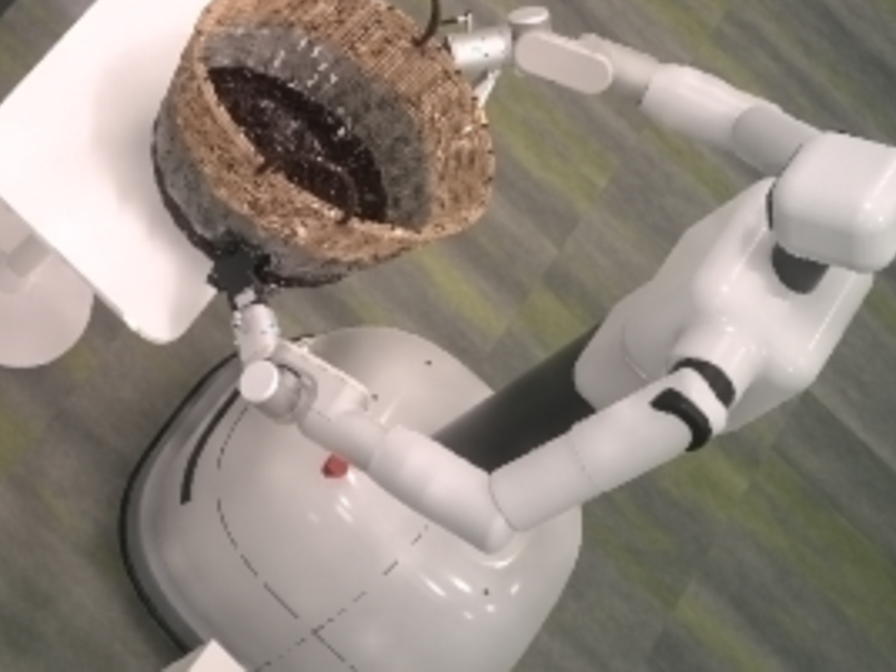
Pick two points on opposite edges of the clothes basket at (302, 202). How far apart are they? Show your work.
Physical size ≈ 43.9 cm
Edge pixels: (154, 183), (454, 66)
Size in pixels = √((454 - 154)² + (183 - 66)²) = 322 px
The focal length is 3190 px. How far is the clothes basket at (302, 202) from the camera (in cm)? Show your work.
Depth = focal length · physical size / size in pixels = 3190 · 43.9 / 322 = 434.9 cm
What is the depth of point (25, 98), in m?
4.42
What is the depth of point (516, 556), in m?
4.58
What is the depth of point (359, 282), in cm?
526.8
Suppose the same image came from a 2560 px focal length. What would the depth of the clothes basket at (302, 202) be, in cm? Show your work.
Depth = focal length · physical size / size in pixels = 2560 · 43.9 / 322 = 349.0 cm
